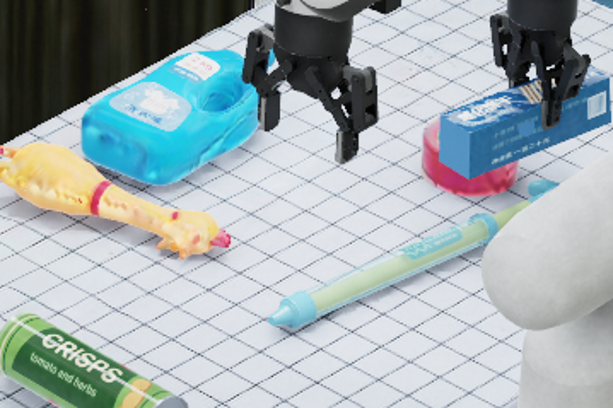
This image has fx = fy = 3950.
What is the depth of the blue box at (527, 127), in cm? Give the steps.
True size ≈ 7.5 cm
Endpoints: (511, 87), (537, 151)
Size in the image = √((537 − 511)² + (151 − 87)²) = 69 px
Distance = focal length × true size / size in the image = 3950 × 7.5 / 69 = 429.3 cm
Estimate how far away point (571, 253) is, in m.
3.488
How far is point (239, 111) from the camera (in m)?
4.368
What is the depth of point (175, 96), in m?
4.367
